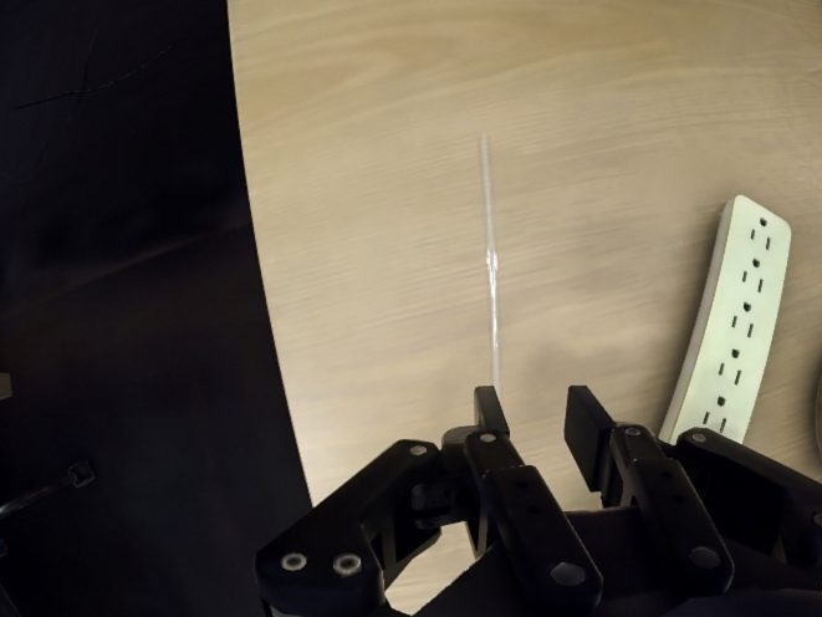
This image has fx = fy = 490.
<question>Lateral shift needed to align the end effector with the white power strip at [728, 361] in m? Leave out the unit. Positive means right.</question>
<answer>0.133</answer>
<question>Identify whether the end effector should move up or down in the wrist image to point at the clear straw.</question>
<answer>up</answer>
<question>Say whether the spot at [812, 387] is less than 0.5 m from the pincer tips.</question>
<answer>yes</answer>
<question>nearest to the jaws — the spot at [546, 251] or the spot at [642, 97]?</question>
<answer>spot at [546, 251]</answer>
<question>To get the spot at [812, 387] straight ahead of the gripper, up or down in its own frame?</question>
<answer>down</answer>
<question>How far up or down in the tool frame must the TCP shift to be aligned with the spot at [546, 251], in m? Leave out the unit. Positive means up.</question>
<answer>0.044</answer>
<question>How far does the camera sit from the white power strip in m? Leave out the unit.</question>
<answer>0.235</answer>
